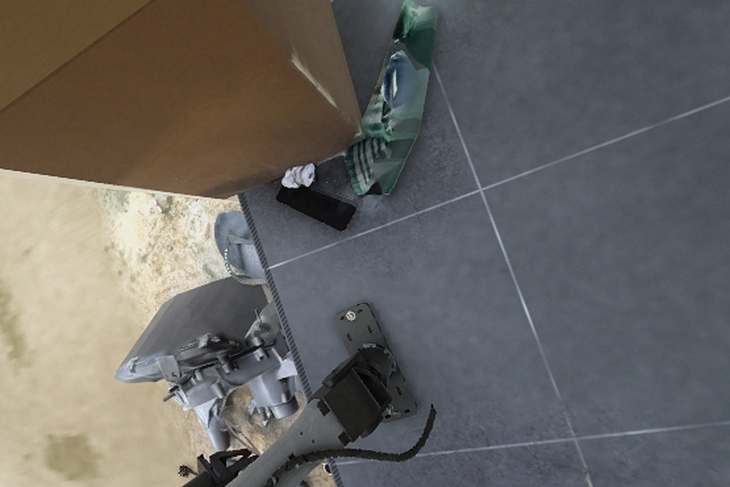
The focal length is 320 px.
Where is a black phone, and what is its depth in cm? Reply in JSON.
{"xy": [334, 213], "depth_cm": 54.9}
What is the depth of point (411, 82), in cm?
45.5
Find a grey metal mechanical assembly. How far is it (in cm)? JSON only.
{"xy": [234, 348], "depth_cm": 62.4}
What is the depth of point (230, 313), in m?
0.664
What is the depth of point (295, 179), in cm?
55.1
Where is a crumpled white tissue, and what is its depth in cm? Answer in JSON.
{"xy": [305, 178], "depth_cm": 54.5}
